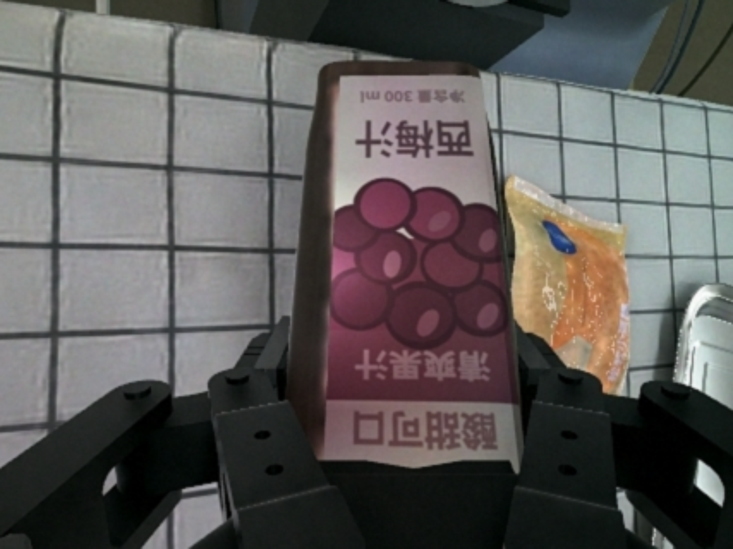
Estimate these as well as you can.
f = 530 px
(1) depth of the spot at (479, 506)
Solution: 7.3cm.
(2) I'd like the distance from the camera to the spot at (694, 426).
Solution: 9.0cm.
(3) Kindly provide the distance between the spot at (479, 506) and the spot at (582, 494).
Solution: 1.4cm.
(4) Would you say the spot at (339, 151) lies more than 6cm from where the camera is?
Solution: Yes.
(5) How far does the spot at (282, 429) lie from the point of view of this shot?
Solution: 8.1cm.
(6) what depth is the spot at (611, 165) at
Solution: 35.6cm.
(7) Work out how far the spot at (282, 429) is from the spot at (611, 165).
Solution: 34.3cm.
